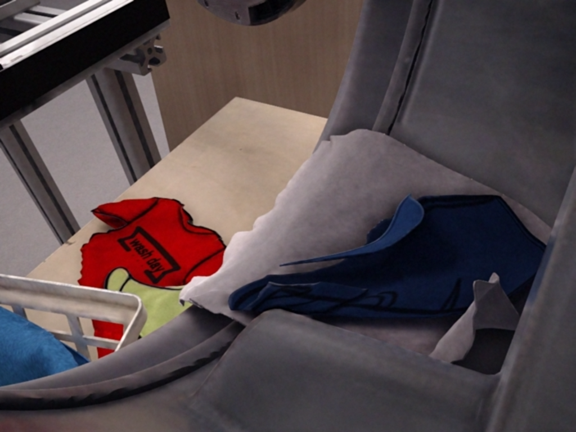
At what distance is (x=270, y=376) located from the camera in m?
0.099

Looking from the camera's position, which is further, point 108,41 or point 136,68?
point 136,68

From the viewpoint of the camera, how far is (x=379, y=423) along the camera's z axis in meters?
0.088

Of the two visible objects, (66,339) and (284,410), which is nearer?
(284,410)

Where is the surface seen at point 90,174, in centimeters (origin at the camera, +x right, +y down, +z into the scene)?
(-66.4, -14.1, 165.6)

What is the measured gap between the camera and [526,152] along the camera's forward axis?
173mm

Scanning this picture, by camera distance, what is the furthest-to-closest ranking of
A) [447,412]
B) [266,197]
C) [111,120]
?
1. [111,120]
2. [266,197]
3. [447,412]

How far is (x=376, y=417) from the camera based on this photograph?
8.8 centimetres

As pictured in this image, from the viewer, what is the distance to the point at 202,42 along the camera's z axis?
2.838ft

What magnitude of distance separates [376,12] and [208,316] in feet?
0.506

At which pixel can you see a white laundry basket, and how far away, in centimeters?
(67,304), 23.3 centimeters

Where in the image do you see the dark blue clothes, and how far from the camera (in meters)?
(374, 279), 0.157 meters

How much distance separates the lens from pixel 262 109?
443 mm

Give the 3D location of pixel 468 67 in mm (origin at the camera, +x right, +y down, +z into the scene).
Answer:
(70, -58, 190)

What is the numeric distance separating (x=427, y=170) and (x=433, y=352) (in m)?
0.082

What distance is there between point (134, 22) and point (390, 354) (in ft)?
1.400

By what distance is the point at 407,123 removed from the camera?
20.0cm

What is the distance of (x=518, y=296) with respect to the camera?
0.148 m

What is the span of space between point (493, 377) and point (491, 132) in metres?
0.118
